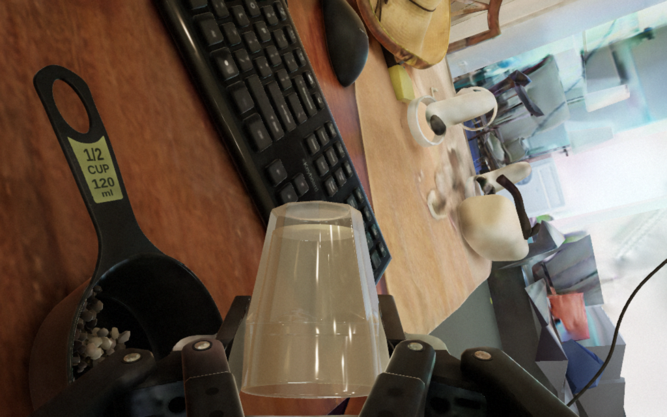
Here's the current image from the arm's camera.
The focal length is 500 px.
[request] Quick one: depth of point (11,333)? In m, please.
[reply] 0.192 m.
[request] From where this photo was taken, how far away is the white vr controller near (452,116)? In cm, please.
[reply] 68.8 cm.
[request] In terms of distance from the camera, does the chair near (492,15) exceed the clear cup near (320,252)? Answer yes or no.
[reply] Yes.
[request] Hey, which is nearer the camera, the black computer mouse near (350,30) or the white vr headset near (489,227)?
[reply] The black computer mouse.
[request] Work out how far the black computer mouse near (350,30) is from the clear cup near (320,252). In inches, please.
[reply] 16.4 in.
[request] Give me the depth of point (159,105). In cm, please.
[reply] 29.1 cm.
